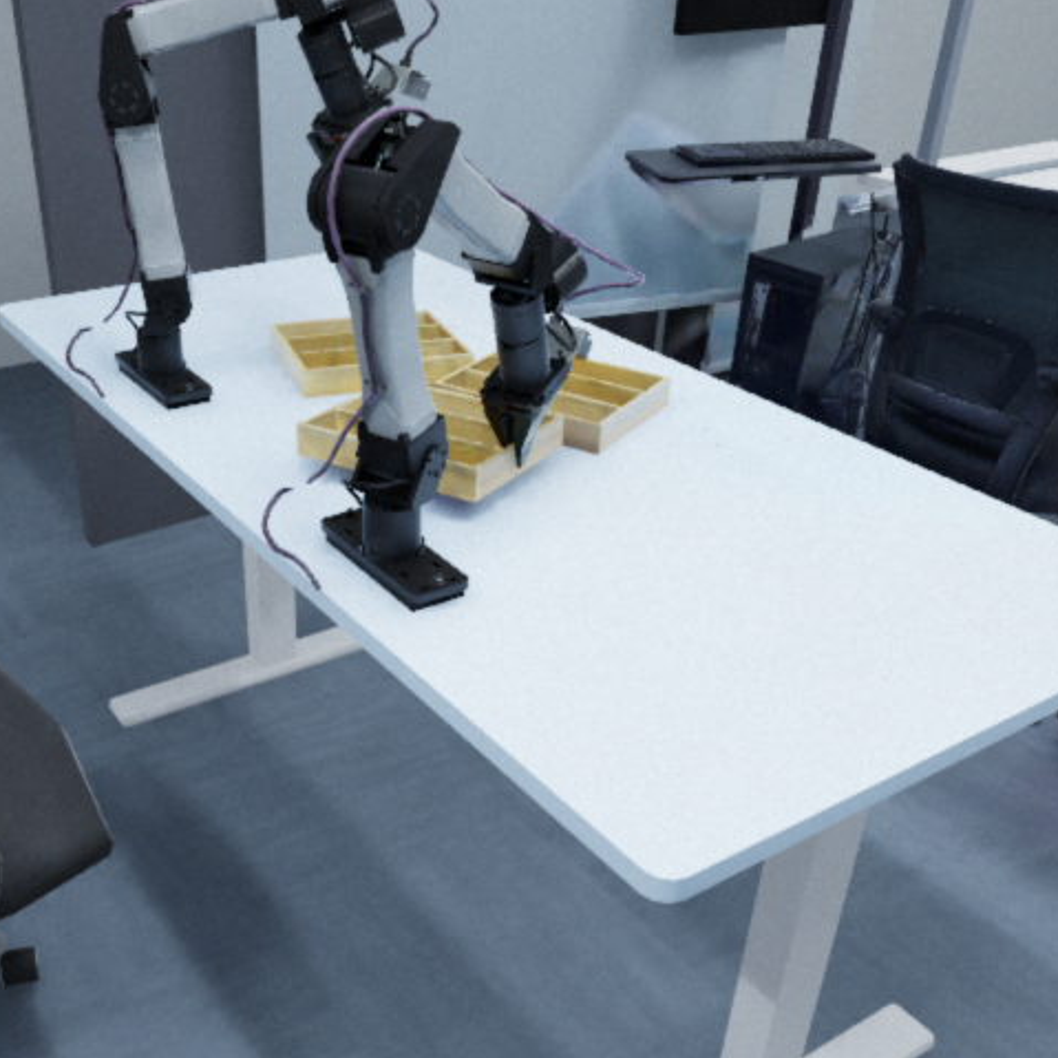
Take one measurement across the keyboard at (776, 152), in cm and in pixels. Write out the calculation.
Real size ≈ 43.9 cm
Endpoints: (677, 156), (863, 149)
Size in the image = √((863 - 677)² + (156 - 149)²) = 186 px
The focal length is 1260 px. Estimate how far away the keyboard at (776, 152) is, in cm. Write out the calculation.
Distance = focal length × real size / size in the image = 1260 × 43.9 / 186 = 297.4 cm
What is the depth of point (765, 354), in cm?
310.9
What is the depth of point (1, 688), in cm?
159.7
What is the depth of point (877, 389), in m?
2.464
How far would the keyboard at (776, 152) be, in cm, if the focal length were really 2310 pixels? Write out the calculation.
Distance = focal length × real size / size in the image = 2310 × 43.9 / 186 = 545.2 cm
